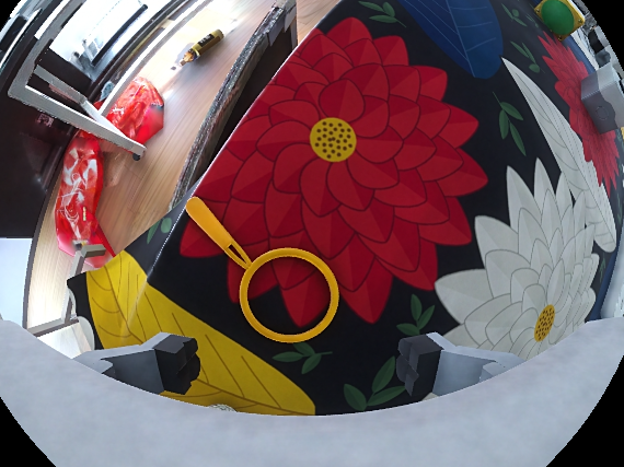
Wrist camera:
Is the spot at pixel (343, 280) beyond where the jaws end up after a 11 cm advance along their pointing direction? No
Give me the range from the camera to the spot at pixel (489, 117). ~14.4 cm
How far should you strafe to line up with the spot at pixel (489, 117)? Right: 15.4 cm
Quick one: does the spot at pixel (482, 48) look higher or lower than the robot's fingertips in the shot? Higher
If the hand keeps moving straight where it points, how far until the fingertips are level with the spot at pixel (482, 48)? ~5.6 cm
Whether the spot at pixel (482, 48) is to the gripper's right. Yes
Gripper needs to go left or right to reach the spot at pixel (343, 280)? Right
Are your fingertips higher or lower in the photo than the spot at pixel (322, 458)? Higher
